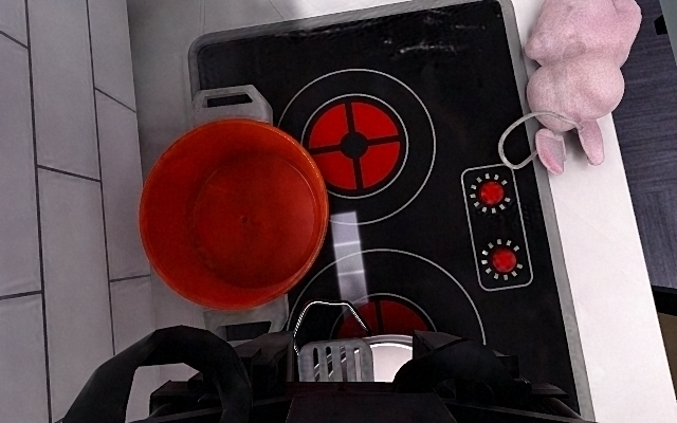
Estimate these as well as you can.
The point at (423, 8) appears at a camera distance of 212 mm.
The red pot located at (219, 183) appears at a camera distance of 204 mm.
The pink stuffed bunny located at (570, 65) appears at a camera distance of 183 mm.
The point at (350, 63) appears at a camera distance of 211 mm.
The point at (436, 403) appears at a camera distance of 66 mm.
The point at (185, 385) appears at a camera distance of 93 mm.
